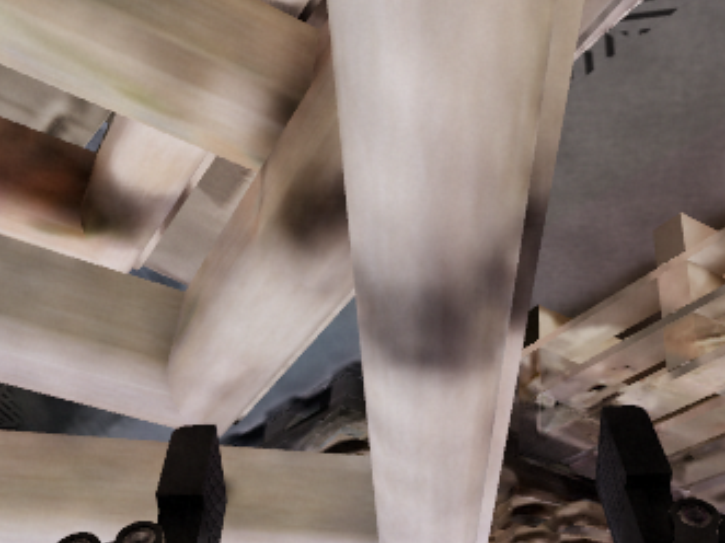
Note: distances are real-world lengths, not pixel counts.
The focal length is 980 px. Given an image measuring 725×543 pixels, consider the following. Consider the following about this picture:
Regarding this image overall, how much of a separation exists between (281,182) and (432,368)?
0.07 metres

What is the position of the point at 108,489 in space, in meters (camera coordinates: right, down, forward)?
(-0.084, 0.072, 0.329)

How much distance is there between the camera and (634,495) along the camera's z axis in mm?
160

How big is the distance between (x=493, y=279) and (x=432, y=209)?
0.086 feet

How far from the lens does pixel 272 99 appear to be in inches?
10.09

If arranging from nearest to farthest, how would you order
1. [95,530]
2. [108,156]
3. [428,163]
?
[428,163], [95,530], [108,156]

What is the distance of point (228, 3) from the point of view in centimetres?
26.2

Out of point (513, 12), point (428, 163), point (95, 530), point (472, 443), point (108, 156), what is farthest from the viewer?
point (108, 156)

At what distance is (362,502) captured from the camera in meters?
0.32

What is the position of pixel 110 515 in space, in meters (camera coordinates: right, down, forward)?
(-0.082, 0.079, 0.324)

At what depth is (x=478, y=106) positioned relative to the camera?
0.427ft

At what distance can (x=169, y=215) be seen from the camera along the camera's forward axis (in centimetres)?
39.0

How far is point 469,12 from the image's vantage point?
0.380ft

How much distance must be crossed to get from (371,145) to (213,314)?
0.469ft

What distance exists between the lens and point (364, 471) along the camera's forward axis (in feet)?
1.08

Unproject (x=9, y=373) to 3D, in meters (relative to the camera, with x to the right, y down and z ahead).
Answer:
(-0.108, 0.031, 0.303)

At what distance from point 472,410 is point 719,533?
6.7 centimetres

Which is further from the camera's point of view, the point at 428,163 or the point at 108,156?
the point at 108,156

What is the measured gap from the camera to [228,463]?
1.089 ft

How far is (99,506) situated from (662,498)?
21.8 centimetres

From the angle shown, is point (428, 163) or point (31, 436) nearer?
point (428, 163)

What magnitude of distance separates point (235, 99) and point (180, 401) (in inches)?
4.22

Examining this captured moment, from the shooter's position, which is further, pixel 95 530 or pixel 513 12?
pixel 95 530
